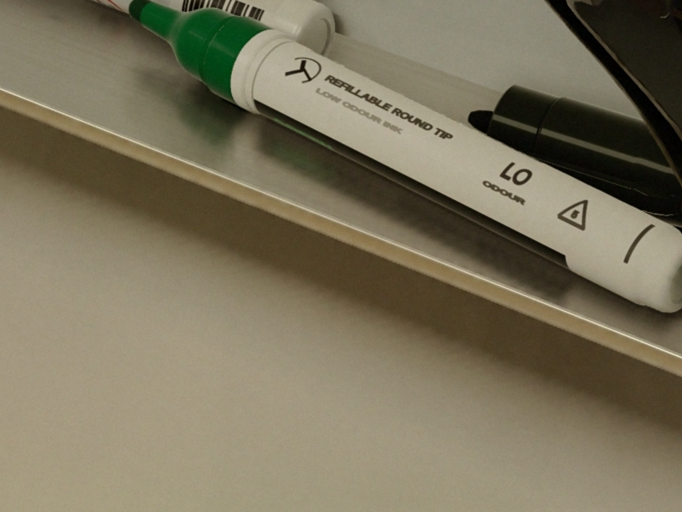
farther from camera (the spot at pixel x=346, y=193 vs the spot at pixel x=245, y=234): the spot at pixel x=245, y=234
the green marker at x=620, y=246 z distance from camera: 0.464 m
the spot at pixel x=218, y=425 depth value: 0.647 m
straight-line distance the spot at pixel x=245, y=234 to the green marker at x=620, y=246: 0.166 m
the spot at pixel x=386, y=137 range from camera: 0.493 m
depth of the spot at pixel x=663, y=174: 0.484 m
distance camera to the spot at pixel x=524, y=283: 0.475 m
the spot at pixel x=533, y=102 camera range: 0.496 m
